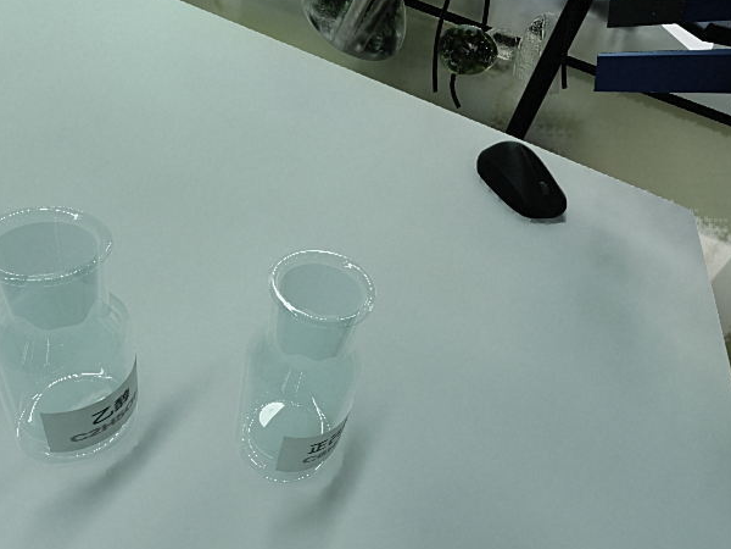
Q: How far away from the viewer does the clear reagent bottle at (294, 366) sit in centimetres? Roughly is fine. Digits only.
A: 17
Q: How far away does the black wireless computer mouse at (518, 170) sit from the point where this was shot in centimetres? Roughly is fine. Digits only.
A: 43
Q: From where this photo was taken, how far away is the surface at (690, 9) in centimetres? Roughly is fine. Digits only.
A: 39
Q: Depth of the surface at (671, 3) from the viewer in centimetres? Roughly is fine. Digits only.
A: 39
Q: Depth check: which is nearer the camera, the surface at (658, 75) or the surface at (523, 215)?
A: surface at (658, 75)
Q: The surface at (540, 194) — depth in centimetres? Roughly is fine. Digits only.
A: 42
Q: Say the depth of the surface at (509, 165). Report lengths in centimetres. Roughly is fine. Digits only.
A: 43
